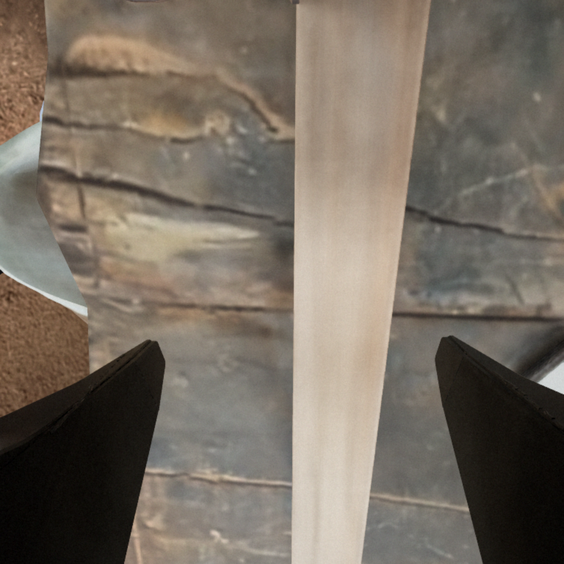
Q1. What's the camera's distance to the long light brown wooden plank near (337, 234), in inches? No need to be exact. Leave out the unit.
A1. 6

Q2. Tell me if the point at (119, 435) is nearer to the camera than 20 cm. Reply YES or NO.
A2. YES

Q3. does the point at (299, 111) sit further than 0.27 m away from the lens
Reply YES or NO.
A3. NO

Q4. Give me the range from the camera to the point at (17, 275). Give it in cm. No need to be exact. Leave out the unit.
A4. 35

